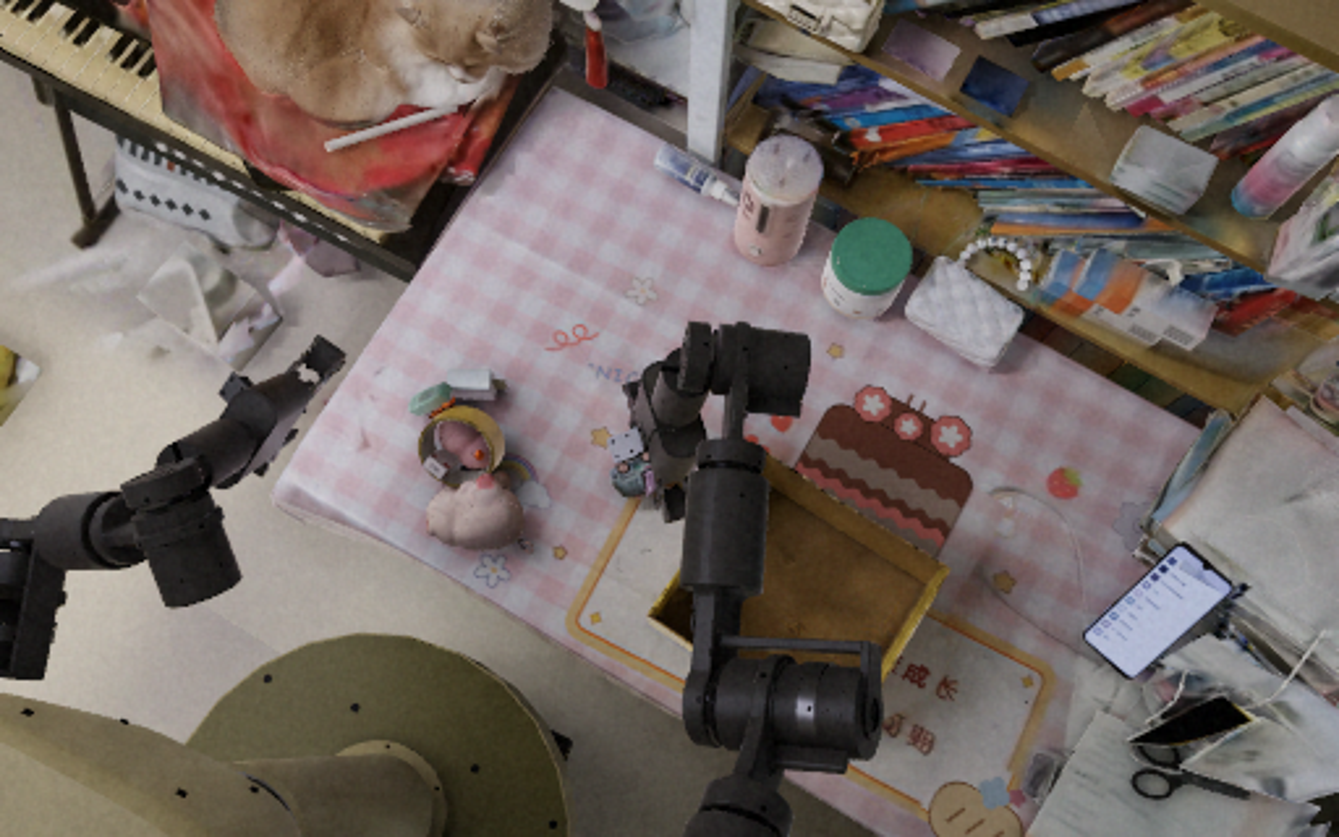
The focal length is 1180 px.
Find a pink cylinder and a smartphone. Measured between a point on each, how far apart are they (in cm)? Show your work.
Pink cylinder: at (785, 192), depth ≈ 127.7 cm
Smartphone: at (1146, 605), depth ≈ 125.9 cm
Gap across the image ≈ 58.6 cm
Depth gap = 127.7 - 125.9 = 1.8 cm
Straight-line distance = sqrt(gap across the image^2 + depth gap^2) = sqrt(58.6^2 + 1.8^2) = 58.6 cm
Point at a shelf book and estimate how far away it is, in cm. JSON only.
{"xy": [1057, 221], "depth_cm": 131.6}
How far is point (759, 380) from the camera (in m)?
0.95
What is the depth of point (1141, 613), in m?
1.26
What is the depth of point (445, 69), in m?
1.35
